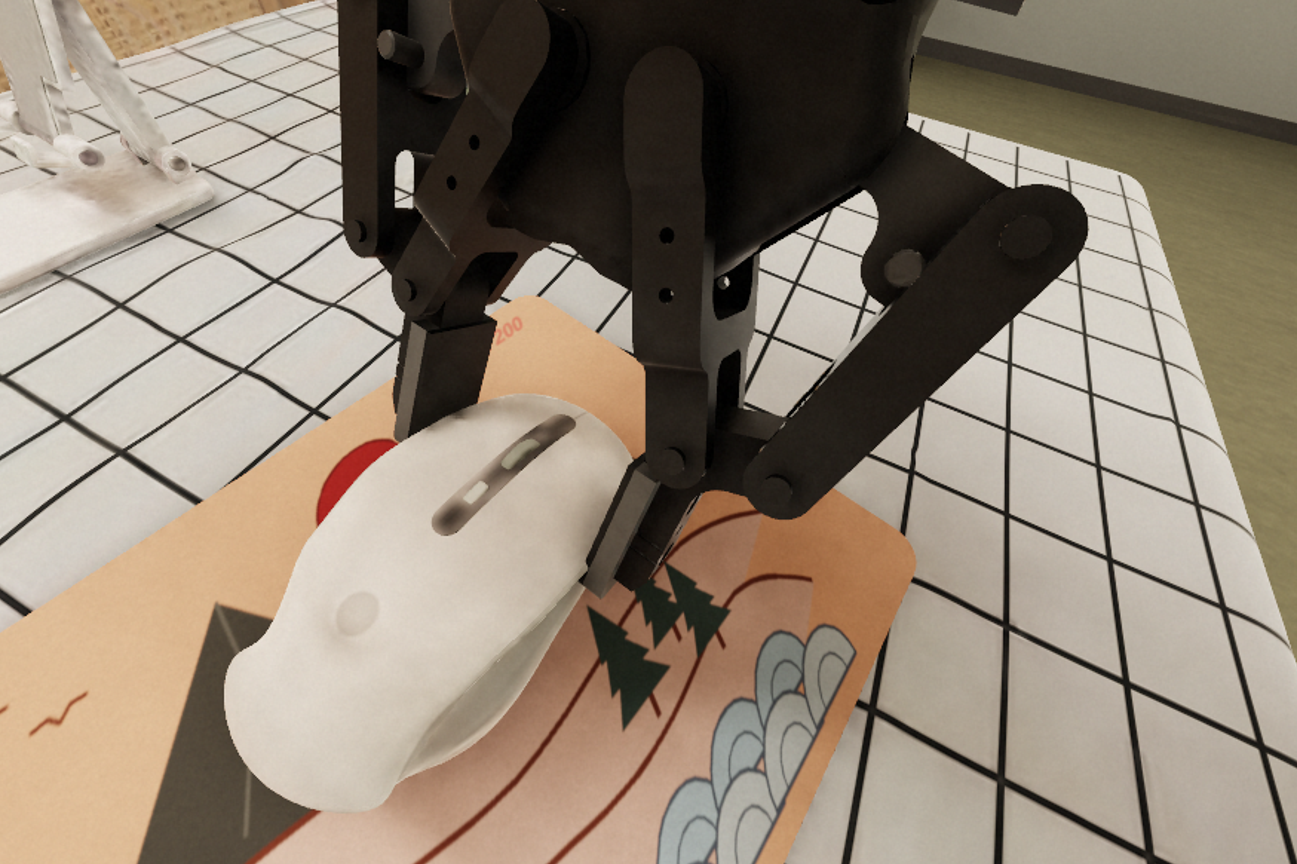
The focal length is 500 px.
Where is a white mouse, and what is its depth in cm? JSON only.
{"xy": [435, 538], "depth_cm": 10.4}
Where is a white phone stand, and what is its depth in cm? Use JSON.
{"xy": [143, 192], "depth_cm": 26.8}
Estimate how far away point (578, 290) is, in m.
0.262
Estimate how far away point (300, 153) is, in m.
0.317
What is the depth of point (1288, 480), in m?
1.156
